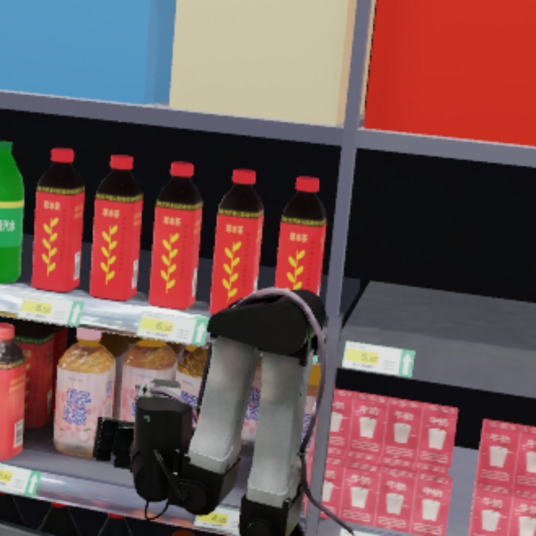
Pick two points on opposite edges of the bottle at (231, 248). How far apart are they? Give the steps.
Real size ≈ 6.9 cm
Edge pixels: (215, 247), (260, 251)
Size in pixels = √((260 - 215)² + (251 - 247)²) = 45 px
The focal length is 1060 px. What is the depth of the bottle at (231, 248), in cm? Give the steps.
Depth = focal length × real size / size in pixels = 1060 × 6.9 / 45 = 162.5 cm
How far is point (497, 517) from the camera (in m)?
1.561
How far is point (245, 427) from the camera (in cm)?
184.3
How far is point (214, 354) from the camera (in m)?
1.309
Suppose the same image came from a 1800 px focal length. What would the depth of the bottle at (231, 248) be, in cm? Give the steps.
Depth = focal length × real size / size in pixels = 1800 × 6.9 / 45 = 276.0 cm
